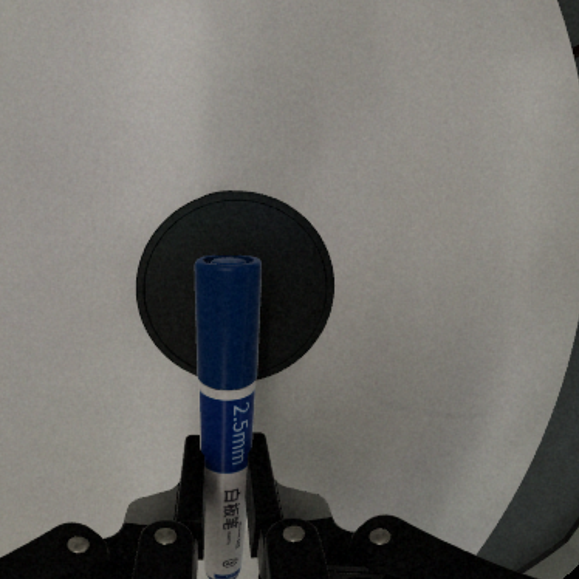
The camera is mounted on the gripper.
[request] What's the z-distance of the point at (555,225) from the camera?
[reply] 30.2 cm
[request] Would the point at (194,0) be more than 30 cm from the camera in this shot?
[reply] no
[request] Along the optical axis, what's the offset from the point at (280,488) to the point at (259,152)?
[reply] 13.8 cm
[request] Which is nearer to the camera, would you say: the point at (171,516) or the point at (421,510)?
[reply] the point at (171,516)
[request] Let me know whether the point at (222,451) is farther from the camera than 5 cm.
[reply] yes
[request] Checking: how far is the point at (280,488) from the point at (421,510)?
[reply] 38.9 cm
